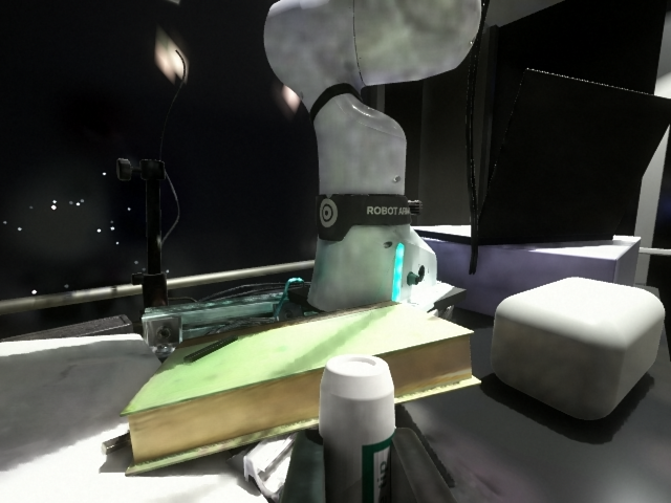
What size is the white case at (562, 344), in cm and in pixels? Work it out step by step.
Real span ≈ 16.9 cm
Edge pixels: (492, 332), (654, 361)
Span in the image = √((654 - 492)² + (361 - 332)²) = 165 px
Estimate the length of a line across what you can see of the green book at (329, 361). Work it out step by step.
Real span ≈ 21.3 cm
Edge pixels: (120, 417), (463, 327)
Span in the image = √((463 - 120)² + (417 - 327)²) = 355 px
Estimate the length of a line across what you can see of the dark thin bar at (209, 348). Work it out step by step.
Real span ≈ 4.9 cm
Edge pixels: (183, 361), (237, 335)
Span in the image = √((237 - 183)² + (361 - 335)²) = 60 px
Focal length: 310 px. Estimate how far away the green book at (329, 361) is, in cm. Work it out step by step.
Depth = focal length × real span / span in the image = 310 × 21.3 / 355 = 18.6 cm
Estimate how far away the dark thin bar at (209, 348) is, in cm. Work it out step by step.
Depth = focal length × real span / span in the image = 310 × 4.9 / 60 = 25.3 cm
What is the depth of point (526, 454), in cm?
23.4
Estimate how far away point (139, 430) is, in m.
0.165
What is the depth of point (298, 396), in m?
0.184
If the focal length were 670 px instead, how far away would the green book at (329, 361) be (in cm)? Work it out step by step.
Depth = focal length × real span / span in the image = 670 × 21.3 / 355 = 40.2 cm
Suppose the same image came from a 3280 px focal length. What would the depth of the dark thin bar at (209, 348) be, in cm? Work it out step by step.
Depth = focal length × real span / span in the image = 3280 × 4.9 / 60 = 267.9 cm
